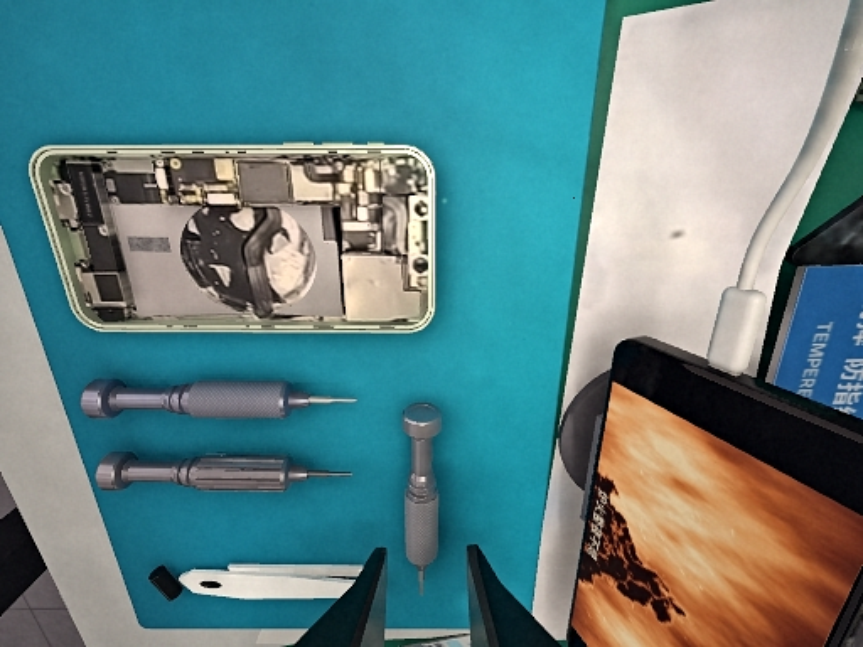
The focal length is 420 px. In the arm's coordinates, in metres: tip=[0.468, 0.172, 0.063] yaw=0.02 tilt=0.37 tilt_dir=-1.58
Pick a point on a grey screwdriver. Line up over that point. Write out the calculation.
Grey screwdriver: at (230, 467)
Spot straight below the gripper: (429, 529)
Offset right in the image ≈ -0.090 m
Offset up in the image ≈ 0.033 m
Image right, in the arm's axes = (cos(yaw), sin(yaw)) = (cos(0.02), sin(0.02)) = (1.000, 0.020)
Image up, in the arm's axes = (-sin(yaw), cos(yaw)) = (-0.020, 1.000)
Move = offset right * image right + offset up * image up = -0.090 * (1.000, 0.020) + 0.033 * (-0.020, 1.000) = (-0.091, 0.031) m
New position = tip + move = (0.468, 0.172) + (-0.091, 0.031) = (0.377, 0.203) m
Distance to move = sqrt((-0.091)^2 + 0.031^2) = 0.096 m
Lined up before moving (within 0.02 m)? 0.096 >= 0.02, so no
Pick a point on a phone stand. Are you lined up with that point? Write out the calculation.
Phone stand: at (585, 408)
Spot straight below the gripper: (429, 529)
Offset right in the image ≈ 0.068 m
Offset up in the image ≈ 0.059 m
Image right, in the arm's axes = (cos(yaw), sin(yaw)) = (cos(0.02), sin(0.02)) = (1.000, 0.020)
Image up, in the arm's axes = (-sin(yaw), cos(yaw)) = (-0.020, 1.000)
Move = offset right * image right + offset up * image up = 0.068 * (1.000, 0.020) + 0.059 * (-0.020, 1.000) = (0.067, 0.060) m
New position = tip + move = (0.468, 0.172) + (0.067, 0.060) = (0.535, 0.232) m
Distance to move = sqrt(0.067^2 + 0.060^2) = 0.090 m
Lined up (within 0.02 m)? 0.090 >= 0.02, so no
